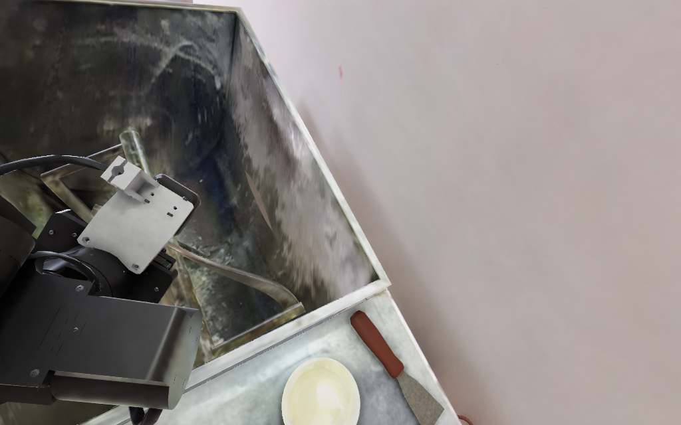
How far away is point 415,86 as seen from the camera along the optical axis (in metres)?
0.404

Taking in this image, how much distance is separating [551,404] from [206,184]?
0.732 metres

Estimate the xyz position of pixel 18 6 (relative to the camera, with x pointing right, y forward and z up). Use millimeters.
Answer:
(-372, 383, 239)

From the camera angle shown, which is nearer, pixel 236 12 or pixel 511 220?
pixel 511 220

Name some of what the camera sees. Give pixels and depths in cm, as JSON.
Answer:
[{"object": "scraper", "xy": [426, 405], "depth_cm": 38.4}]

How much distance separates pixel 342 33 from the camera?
0.488 m

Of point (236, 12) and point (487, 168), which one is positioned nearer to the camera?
point (487, 168)

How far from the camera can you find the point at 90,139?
588 mm

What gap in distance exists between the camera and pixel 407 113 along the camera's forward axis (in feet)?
1.394

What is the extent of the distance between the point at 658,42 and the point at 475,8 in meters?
0.152

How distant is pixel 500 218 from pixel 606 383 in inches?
6.99

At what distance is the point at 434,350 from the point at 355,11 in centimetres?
49.3

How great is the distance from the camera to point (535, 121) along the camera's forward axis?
11.99 inches

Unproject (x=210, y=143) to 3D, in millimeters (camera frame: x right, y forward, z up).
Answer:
(-293, 745, 156)

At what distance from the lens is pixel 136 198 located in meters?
0.252

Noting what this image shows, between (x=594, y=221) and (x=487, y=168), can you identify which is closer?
(x=594, y=221)

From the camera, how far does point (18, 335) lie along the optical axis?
156 mm

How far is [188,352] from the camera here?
0.673ft
